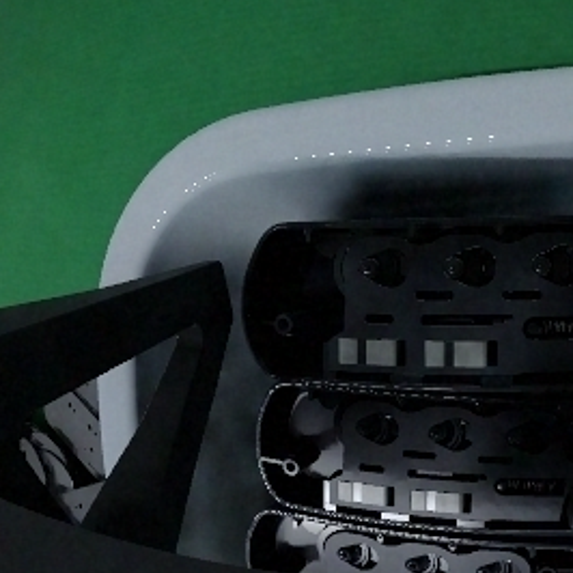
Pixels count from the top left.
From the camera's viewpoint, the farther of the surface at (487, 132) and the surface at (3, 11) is the surface at (3, 11).
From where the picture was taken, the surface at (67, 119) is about 10 inches away.
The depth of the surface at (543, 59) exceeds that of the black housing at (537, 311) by 2 inches.
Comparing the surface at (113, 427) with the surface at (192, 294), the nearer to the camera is the surface at (192, 294).
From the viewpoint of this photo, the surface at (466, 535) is 4 inches away.
